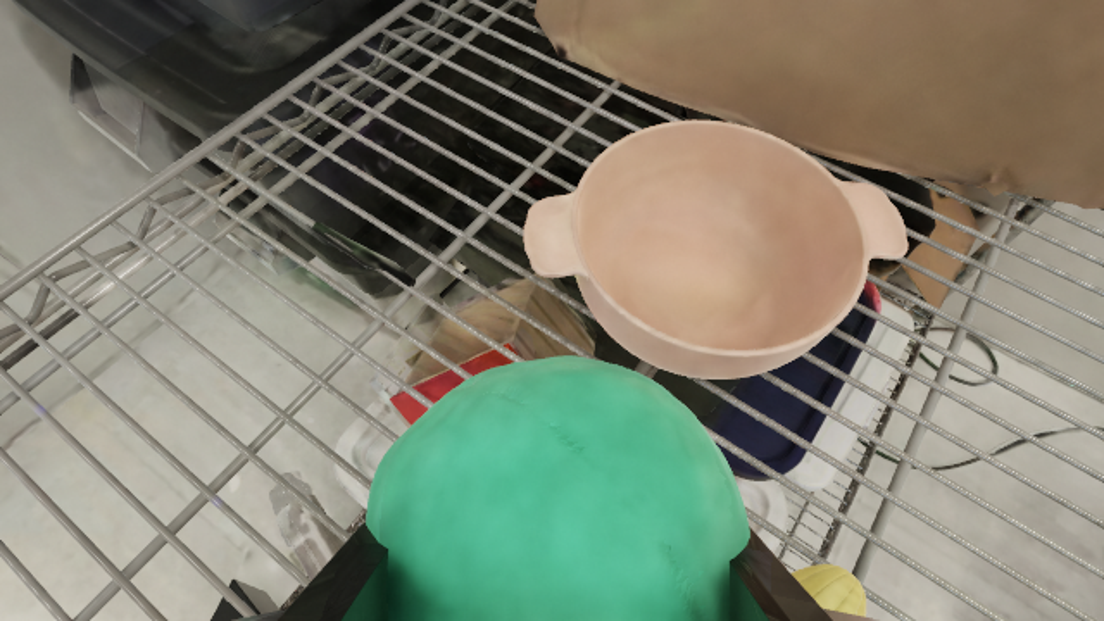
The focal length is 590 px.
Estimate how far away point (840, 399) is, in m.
0.708
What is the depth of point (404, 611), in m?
0.085
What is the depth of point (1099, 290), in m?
0.294
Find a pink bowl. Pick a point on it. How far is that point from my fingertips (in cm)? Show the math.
Where the fingertips would meet: pixel (555, 575), depth ≈ 10.4 cm
Pink bowl: pixel (697, 233), depth ≈ 30.2 cm
Ahead = object depth - fingertip depth = 30.2 - 10.4 = 19.8 cm
Right of the fingertips ≈ 7.4 cm
Down from the fingertips ≈ -8.6 cm
Total distance = √(ahead² + right² + down²) = √(19.8² + 7.4² + (-8.6)²) = 22.8 cm
